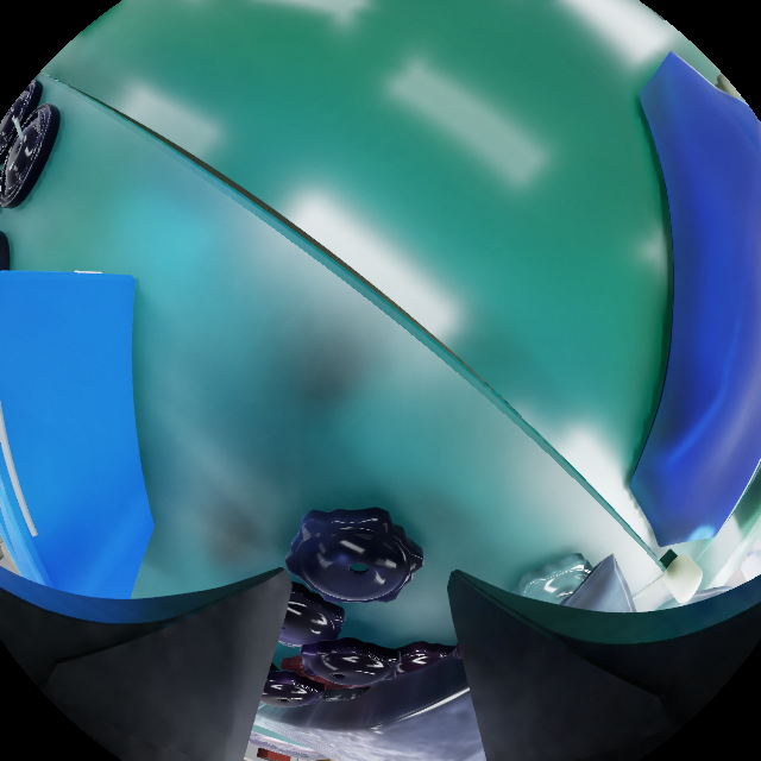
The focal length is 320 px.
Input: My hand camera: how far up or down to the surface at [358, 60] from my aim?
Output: The up/down move of the end effector in its own frame that lines it up with the surface at [358, 60] is 196 mm up.
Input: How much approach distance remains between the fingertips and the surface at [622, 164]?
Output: The surface at [622, 164] lies ahead of the gripper tips, along the gripper axis, by 57 mm.
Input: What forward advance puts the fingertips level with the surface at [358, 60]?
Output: The approach depth from the fingertips to the surface at [358, 60] is about 63 mm.
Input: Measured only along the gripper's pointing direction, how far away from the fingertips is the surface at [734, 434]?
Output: The approach-axis offset between the TCP and the surface at [734, 434] is 19 mm.
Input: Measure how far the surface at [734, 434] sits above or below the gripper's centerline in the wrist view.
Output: In the gripper's frame, the surface at [734, 434] sits relative to its pointing line, up or down, at 32 mm up.
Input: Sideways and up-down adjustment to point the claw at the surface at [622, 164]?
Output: The sideways and vertical offset from the gripper's axis to the surface at [622, 164] is 117 mm to the right and 160 mm up.
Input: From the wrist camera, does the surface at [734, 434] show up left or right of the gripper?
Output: The side of the gripper that the surface at [734, 434] is on is the right.
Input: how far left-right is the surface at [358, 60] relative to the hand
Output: I need to move sideways to line up with the surface at [358, 60], and the move is 5 mm to the left.
